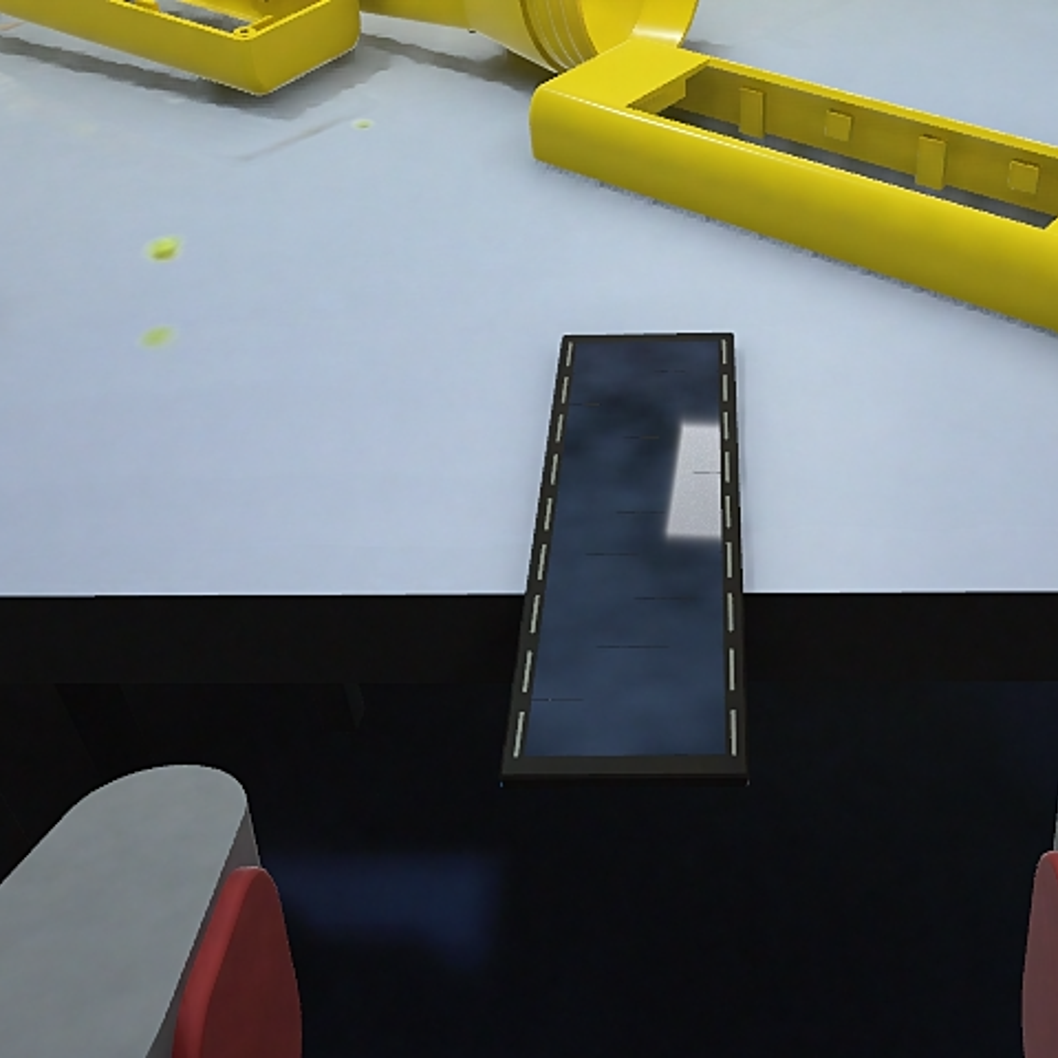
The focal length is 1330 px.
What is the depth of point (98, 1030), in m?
0.113
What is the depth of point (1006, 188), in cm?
26.3
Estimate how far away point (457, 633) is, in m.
0.190
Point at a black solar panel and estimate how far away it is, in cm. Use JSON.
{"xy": [638, 591], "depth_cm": 17.9}
